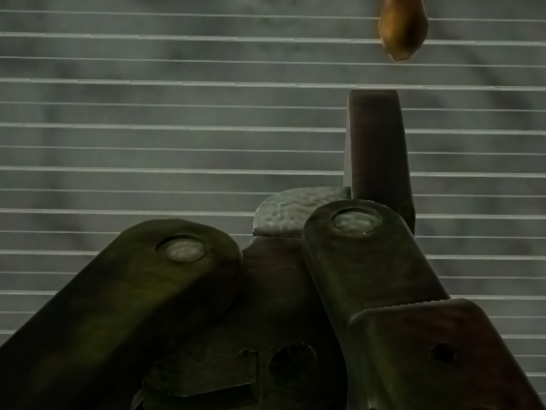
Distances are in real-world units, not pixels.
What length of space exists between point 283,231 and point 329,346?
0.016 m

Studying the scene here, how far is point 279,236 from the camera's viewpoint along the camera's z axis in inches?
5.21

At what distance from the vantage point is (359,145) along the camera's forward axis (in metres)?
0.146

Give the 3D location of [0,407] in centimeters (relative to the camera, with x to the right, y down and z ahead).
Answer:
(-2.3, 1.7, 9.5)

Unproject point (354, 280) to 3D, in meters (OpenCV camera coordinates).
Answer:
(0.008, 0.007, 0.112)

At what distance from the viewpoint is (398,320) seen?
0.099 metres

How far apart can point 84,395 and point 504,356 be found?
3.6cm

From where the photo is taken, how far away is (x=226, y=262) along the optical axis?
0.381 ft

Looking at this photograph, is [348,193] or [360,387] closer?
[360,387]

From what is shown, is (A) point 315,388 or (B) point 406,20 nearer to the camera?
(A) point 315,388

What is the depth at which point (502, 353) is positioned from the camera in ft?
0.310

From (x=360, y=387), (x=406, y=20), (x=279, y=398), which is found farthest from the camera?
(x=406, y=20)

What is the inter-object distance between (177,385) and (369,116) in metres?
0.051

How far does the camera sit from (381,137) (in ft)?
0.484

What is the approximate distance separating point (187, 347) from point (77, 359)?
18 mm

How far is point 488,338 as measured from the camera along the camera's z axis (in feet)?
0.316

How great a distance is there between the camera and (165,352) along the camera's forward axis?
110mm

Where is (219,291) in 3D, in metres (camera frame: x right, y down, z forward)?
(-0.005, 0.009, 0.114)

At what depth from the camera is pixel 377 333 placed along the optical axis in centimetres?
9.7

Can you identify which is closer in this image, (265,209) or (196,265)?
(196,265)

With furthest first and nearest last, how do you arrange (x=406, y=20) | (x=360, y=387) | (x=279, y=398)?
1. (x=406, y=20)
2. (x=279, y=398)
3. (x=360, y=387)
